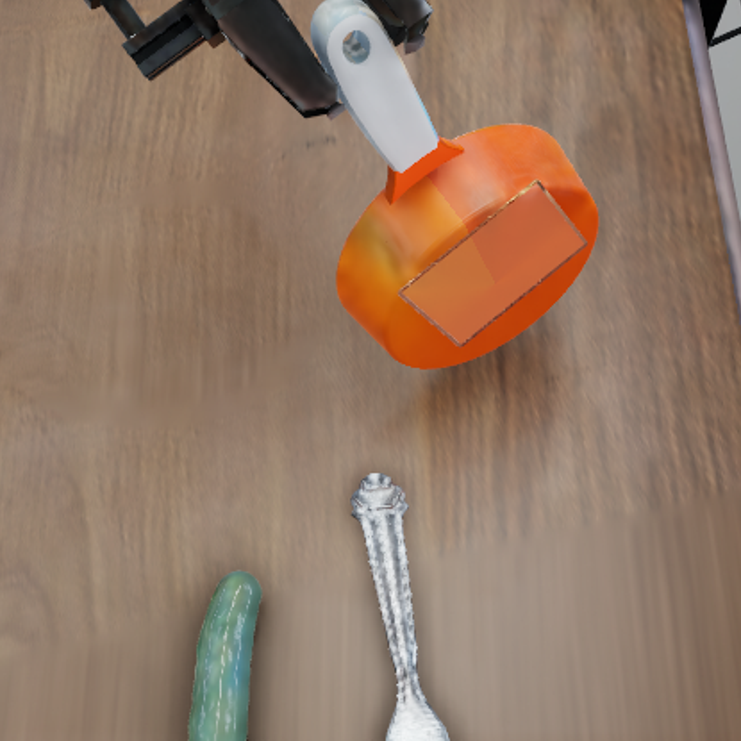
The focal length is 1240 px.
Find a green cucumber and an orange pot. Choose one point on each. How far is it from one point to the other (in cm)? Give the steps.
Green cucumber: at (216, 704), depth ≈ 39.6 cm
Orange pot: at (472, 247), depth ≈ 38.5 cm
Offset in the image plane ≈ 16.7 cm
Depth offset = 39.6 − 38.5 = 1.1 cm
Total distance = √(offset in the image plane² + depth offset²) = √(16.7² + 1.1²) = 16.7 cm
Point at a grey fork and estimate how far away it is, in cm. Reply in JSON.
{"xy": [391, 582], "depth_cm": 42.9}
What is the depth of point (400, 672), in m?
0.416
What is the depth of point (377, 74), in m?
0.336
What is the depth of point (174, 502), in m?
0.447
